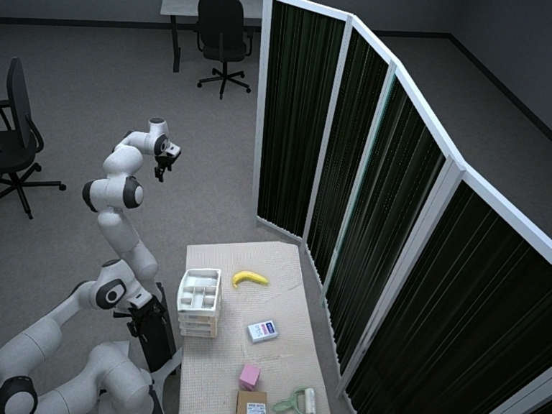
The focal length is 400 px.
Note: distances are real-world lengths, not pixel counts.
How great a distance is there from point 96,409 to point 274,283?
3.080ft

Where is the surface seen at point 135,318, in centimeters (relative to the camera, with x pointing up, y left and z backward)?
(-40.7, 51.6, -146.9)

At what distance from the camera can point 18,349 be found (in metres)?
1.110

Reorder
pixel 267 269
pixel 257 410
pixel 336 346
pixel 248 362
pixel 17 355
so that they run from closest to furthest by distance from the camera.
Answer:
pixel 17 355 → pixel 257 410 → pixel 248 362 → pixel 267 269 → pixel 336 346

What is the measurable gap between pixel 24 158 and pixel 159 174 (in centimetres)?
164.8

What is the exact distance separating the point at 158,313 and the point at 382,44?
1.420m

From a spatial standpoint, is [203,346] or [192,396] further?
[203,346]

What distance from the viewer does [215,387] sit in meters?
1.675

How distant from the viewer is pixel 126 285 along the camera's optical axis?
140.7 centimetres

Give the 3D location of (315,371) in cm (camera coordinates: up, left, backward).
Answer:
(-72.1, -17.2, -175.7)

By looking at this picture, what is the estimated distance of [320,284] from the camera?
9.217 feet

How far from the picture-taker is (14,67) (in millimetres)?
2635

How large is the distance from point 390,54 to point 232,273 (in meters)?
1.273

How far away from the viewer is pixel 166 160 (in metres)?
1.940

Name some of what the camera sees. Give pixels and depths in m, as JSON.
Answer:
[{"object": "yellow banana", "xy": [247, 273], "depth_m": 2.048}, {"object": "pink block", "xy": [249, 380], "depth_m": 1.637}, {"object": "white sponge pack", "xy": [252, 330], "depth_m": 1.845}, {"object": "green lint roller", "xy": [310, 401], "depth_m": 1.624}]

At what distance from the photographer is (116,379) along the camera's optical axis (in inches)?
50.59

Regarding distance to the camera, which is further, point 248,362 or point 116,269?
point 248,362

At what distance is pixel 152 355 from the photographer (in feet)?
7.225
